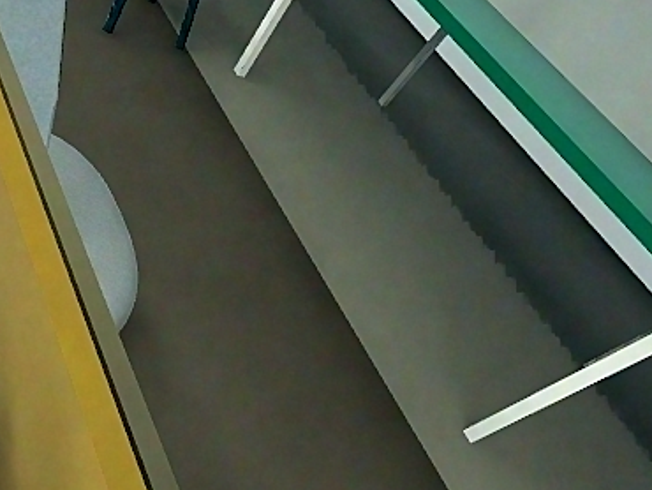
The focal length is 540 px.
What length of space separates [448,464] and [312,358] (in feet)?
1.604

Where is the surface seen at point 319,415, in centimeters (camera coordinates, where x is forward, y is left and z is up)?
(137.9, 2.2, -43.6)

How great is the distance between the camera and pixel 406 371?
1717 mm

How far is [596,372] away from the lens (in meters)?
1.466

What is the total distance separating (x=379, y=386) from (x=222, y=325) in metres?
0.519

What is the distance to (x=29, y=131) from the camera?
7.2cm

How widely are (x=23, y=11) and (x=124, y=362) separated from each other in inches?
24.16

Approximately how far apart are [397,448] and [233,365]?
1.694 ft

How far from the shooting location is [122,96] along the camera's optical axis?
1.715 meters

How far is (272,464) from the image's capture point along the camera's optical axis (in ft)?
3.925

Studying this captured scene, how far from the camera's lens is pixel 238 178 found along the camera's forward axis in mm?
1821

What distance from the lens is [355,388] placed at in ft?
4.997

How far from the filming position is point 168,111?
5.963ft

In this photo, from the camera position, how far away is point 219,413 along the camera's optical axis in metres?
1.191

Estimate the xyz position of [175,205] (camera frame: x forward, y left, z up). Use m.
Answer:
(1.539, 0.449, 0.118)

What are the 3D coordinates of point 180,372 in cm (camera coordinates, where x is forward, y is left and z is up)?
(119.2, 33.7, -29.4)

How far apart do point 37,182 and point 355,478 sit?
4.545ft

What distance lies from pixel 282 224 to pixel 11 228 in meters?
1.752
